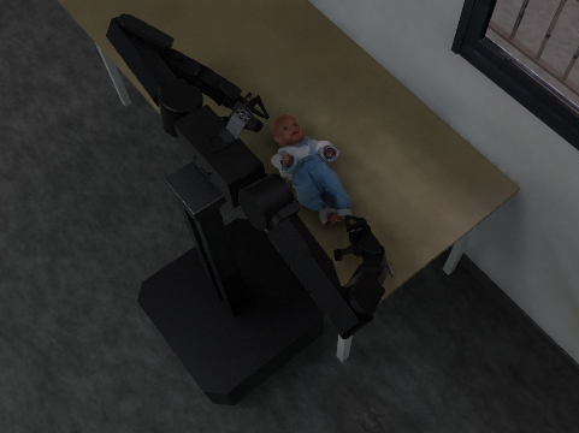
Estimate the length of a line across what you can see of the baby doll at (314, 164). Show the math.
True size ≈ 18.9 cm
Edges: (291, 181), (336, 149)
Apparent size = sqrt((336 - 291)^2 + (181 - 149)^2) = 55 px
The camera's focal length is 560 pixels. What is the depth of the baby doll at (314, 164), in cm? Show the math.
Distance = focal length * true size / apparent size = 560 * 18.9 / 55 = 192.4 cm
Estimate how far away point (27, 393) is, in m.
2.342
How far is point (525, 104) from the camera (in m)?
1.766
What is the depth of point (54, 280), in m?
2.581
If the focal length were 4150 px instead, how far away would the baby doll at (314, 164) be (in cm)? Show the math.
Distance = focal length * true size / apparent size = 4150 * 18.9 / 55 = 1426.1 cm
